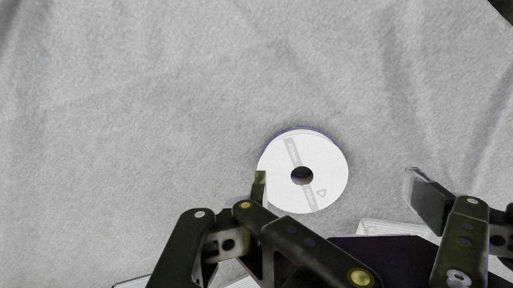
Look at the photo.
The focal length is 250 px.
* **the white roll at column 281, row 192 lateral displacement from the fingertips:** left by 35 millimeters
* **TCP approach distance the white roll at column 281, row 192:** 55 millimeters
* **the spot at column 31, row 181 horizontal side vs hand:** left
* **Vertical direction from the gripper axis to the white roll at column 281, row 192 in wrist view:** down
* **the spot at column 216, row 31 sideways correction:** left by 87 millimeters
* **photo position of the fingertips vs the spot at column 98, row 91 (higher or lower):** lower
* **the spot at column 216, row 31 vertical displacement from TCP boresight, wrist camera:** up by 98 millimeters
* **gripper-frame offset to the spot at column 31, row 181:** left by 292 millimeters, then down by 45 millimeters, then forward by 83 millimeters
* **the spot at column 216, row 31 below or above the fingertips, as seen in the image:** above
